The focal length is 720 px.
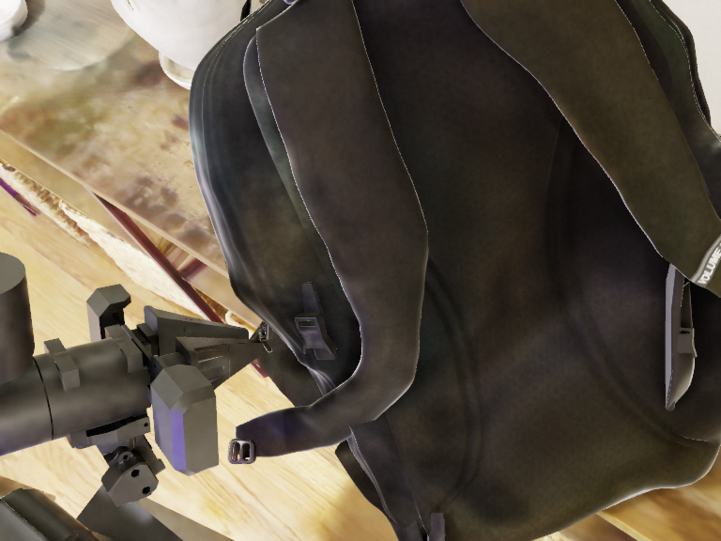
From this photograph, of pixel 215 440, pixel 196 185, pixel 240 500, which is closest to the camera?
pixel 215 440

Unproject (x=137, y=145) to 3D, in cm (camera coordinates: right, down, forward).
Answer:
(-28.0, -15.7, 90.5)

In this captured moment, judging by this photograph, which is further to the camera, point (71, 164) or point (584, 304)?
point (71, 164)

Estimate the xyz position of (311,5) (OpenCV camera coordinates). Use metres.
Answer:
(-0.025, -0.134, 0.365)

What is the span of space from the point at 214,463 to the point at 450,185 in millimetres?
235

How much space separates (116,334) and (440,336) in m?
0.235

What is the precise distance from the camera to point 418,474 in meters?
0.574

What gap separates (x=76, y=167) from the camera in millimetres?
910

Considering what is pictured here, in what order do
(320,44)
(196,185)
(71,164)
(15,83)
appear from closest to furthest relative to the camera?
(320,44) → (196,185) → (71,164) → (15,83)

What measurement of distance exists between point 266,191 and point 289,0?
0.431ft

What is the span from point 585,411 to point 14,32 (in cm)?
99.8

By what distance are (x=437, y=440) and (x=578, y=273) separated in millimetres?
170

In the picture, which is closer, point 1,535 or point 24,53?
point 1,535

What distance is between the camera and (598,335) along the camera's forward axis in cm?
53.5

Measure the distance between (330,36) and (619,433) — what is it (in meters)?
0.355

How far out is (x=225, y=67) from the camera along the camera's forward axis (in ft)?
1.344

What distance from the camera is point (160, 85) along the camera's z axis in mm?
953

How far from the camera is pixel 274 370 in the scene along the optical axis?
0.702 meters

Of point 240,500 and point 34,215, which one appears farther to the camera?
point 34,215

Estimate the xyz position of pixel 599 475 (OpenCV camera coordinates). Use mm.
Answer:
(179, 154, 541)

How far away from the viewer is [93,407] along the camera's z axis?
46.6 cm

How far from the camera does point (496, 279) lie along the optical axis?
0.530 metres

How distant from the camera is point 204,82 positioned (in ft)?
1.382
